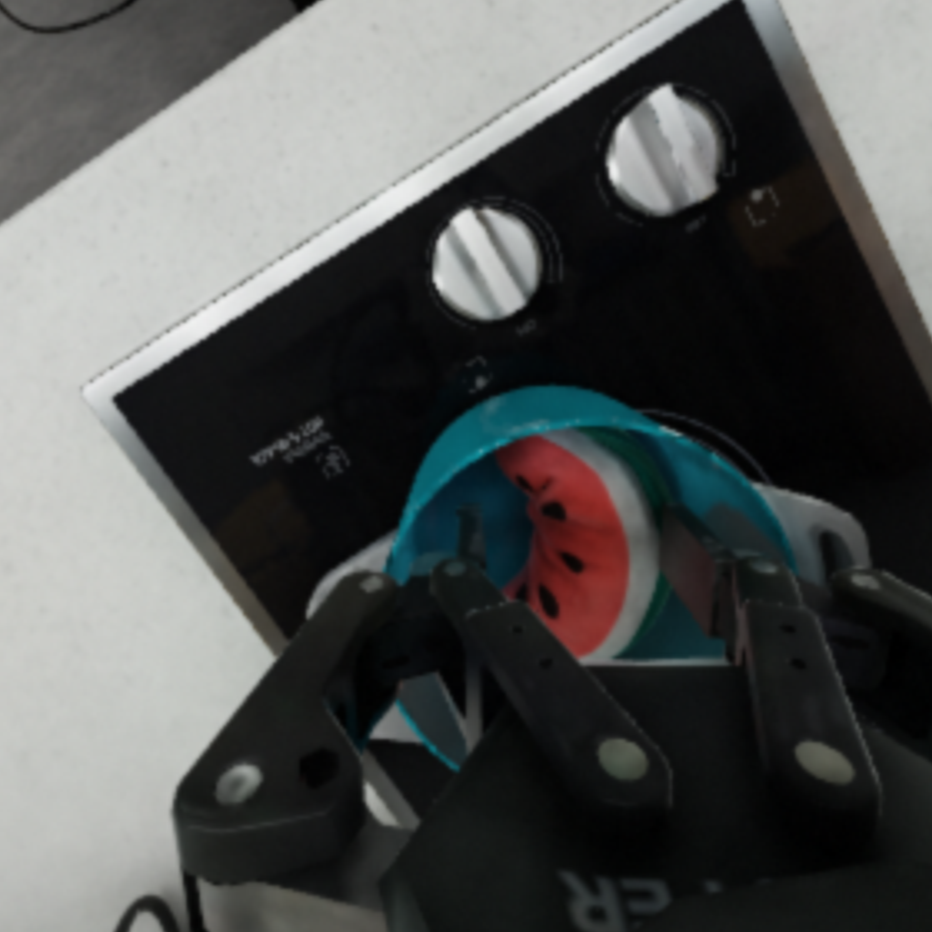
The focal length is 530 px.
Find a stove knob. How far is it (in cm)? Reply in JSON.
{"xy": [647, 174], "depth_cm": 19.1}
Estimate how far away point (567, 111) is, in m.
0.193
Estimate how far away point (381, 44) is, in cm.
19.4
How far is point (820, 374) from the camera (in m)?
0.209
